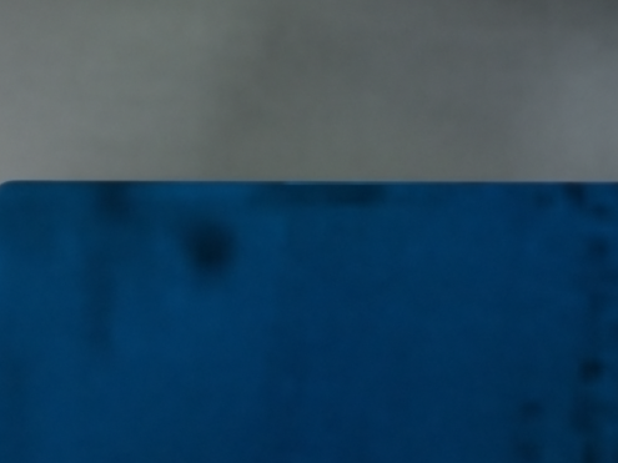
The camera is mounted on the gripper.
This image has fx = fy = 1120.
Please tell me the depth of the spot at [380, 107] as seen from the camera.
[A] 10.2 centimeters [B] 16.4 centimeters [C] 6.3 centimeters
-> B
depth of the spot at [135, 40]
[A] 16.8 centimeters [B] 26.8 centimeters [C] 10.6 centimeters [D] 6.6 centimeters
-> A
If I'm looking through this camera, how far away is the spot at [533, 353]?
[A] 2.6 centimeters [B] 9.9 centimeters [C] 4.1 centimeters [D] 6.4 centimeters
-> D
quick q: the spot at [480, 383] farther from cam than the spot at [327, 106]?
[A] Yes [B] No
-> B
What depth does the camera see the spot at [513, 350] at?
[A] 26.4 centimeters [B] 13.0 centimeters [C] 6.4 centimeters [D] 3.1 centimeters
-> C
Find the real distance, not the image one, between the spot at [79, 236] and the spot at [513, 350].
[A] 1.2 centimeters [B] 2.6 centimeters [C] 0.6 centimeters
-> B
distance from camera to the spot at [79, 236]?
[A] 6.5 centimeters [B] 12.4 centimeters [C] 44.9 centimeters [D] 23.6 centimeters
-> A
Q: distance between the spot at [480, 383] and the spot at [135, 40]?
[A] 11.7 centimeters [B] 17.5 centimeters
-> A
